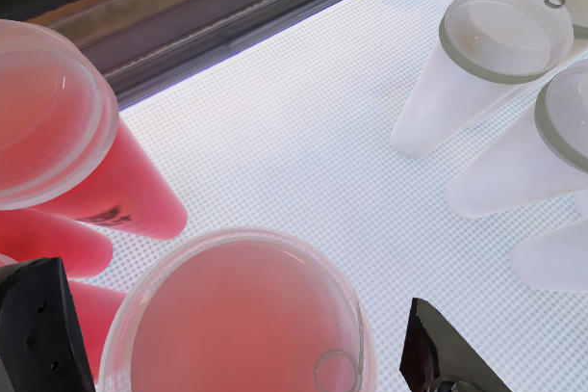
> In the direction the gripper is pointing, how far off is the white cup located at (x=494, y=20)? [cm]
12.4 centimeters along the approach axis.
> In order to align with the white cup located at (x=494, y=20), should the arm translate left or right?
Easy: right.
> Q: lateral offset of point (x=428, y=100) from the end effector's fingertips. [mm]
153 millimeters right, approximately.
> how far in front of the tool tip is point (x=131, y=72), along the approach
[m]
Something like 0.265 meters.
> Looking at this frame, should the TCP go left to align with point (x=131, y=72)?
yep
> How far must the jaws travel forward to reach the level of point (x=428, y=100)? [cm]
17.1 centimeters forward.
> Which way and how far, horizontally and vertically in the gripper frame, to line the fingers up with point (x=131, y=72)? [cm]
Shift 17.9 centimeters left and 14.3 centimeters up.
